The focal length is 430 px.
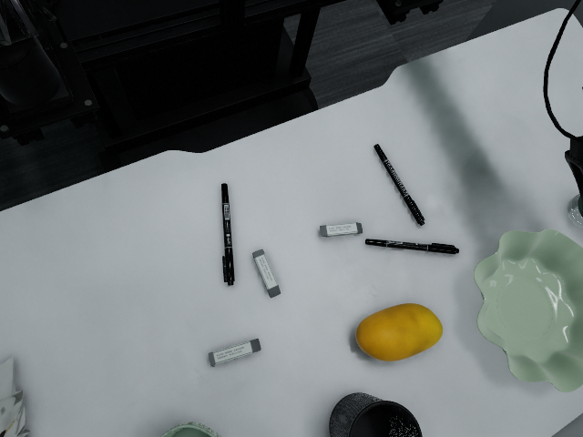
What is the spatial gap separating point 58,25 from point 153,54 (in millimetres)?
185

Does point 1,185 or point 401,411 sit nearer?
point 401,411

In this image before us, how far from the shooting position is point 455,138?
2.267ft

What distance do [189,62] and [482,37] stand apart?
24.99 inches

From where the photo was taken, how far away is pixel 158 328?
0.554 meters

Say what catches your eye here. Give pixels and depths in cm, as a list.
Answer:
- yellow mango [396, 334]: 53.6 cm
- black pen [225, 216]: 59.4 cm
- pale green wavy plate [528, 274]: 63.6 cm

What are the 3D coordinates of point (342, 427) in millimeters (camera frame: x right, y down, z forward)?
(58, 238, 490)

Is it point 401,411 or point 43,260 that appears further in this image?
point 43,260

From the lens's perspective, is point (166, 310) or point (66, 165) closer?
point (166, 310)

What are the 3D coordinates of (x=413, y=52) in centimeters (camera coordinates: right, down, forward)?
(47.0, -64.1, 164.7)

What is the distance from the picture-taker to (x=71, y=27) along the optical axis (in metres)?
0.661

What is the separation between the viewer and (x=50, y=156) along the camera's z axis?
4.431 ft

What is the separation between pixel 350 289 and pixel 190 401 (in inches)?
9.76

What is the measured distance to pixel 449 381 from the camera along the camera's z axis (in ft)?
1.914

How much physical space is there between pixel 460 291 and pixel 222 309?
0.340 m

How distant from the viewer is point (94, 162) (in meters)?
1.363

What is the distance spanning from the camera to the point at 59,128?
137.8 centimetres

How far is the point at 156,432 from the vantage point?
0.522 m
